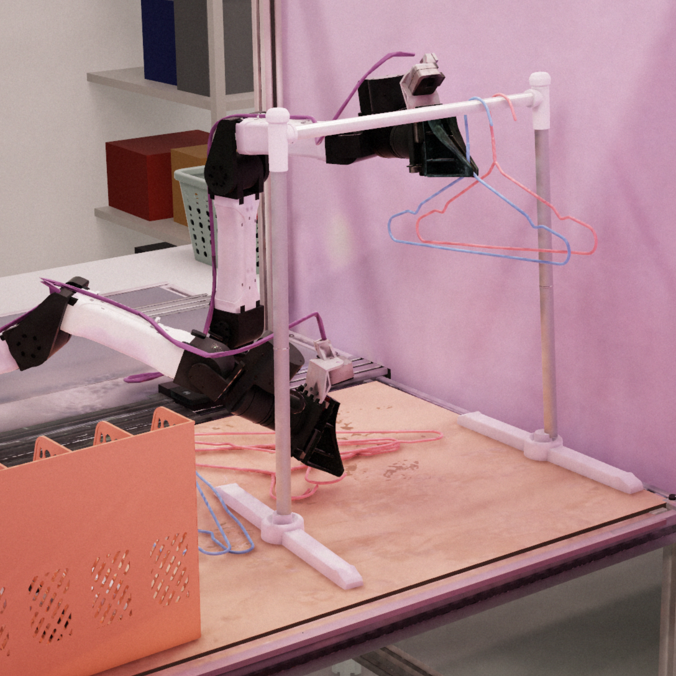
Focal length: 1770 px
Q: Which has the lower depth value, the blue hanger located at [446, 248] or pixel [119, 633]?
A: pixel [119, 633]
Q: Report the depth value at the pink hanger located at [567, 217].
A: about 2.43 m
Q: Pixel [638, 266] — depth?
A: about 2.56 m
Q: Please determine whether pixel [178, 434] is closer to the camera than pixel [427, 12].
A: yes
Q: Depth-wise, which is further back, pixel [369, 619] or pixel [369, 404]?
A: pixel [369, 404]
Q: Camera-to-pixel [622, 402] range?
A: about 2.64 m
